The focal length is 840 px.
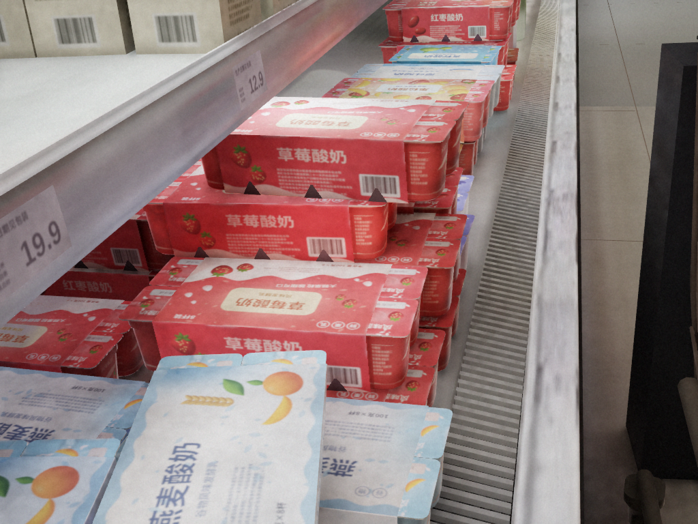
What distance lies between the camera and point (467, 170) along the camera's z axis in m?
1.287

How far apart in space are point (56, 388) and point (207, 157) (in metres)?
0.247

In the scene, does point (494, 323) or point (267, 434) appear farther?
point (494, 323)

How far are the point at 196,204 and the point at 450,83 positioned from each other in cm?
65.1

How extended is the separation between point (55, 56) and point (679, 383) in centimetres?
67.3

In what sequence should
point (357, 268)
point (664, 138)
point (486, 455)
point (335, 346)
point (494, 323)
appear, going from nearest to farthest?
1. point (335, 346)
2. point (486, 455)
3. point (357, 268)
4. point (494, 323)
5. point (664, 138)

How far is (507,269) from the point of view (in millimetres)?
1038

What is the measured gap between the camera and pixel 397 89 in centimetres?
130.1

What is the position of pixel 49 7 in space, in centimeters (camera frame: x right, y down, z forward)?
(-21.2, -18.0, 59.5)

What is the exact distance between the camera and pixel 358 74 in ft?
4.704

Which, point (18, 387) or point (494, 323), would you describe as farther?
point (494, 323)

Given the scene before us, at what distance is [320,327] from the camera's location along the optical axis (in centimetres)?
67.6

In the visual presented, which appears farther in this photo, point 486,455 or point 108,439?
point 486,455

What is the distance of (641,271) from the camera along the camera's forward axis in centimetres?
134.4

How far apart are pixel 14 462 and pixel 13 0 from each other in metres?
0.321

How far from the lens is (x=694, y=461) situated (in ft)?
4.359

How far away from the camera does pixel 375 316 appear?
2.259 ft

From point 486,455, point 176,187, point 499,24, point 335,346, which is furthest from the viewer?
point 499,24

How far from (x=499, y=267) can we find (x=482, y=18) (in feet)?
2.335

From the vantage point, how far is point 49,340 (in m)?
0.809

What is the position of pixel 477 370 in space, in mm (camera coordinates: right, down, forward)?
(127, 107, 832)

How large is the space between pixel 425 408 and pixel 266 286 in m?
0.182

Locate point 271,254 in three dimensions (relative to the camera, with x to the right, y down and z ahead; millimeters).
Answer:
(-73, -7, 794)
